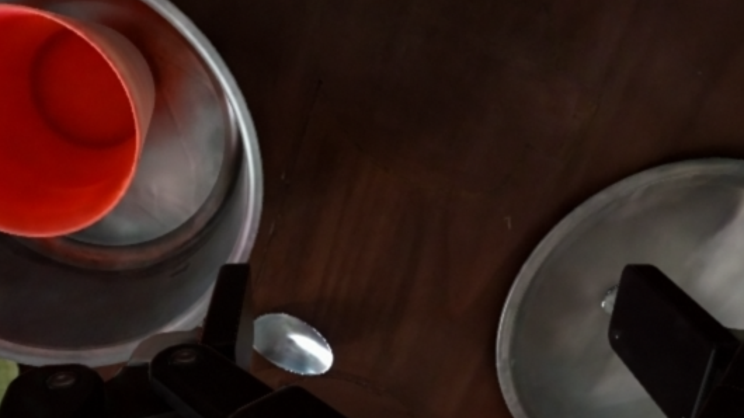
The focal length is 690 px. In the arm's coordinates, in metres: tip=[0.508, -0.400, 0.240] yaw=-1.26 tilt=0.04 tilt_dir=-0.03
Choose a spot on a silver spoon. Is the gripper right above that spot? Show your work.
Silver spoon: pixel (278, 328)
Spot straight below the gripper: (366, 131)
Offset right in the picture ~ -0.043 m
Offset up in the picture ~ -0.104 m
Picture right, in the arm's axes = (cos(yaw), sin(yaw)) = (cos(-1.26), sin(-1.26)) = (0.306, -0.952)
Picture up, in the arm's axes = (-sin(yaw), cos(yaw)) = (0.952, 0.306)
Move = offset right * picture right + offset up * picture up = -0.043 * (0.306, -0.952) + (-0.104) * (0.952, 0.306) = (-0.112, 0.009) m
Goal = tip + move = (0.508, -0.400) + (-0.112, 0.009) = (0.396, -0.391) m
Length of the move = sqrt((-0.112)**2 + 0.009**2) = 0.112 m
Lined up (within 0.02 m)? 0.112 >= 0.02, so no
